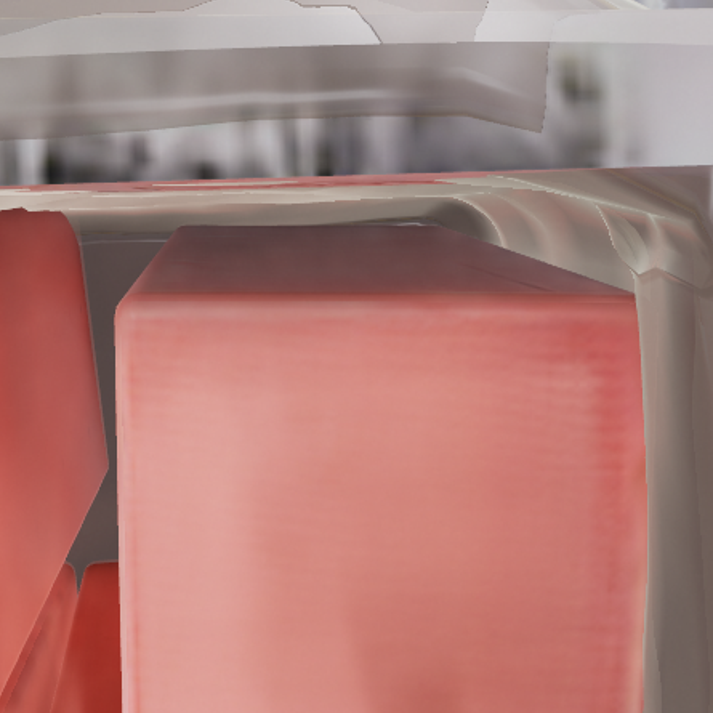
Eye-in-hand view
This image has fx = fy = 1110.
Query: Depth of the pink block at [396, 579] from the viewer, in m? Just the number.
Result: 0.183
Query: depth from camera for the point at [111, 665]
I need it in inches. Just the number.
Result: 11.5
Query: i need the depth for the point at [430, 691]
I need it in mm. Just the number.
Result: 188
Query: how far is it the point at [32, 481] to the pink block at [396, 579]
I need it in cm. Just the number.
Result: 9.2
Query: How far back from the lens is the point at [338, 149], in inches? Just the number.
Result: 4.9
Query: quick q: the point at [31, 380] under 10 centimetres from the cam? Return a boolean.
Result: False
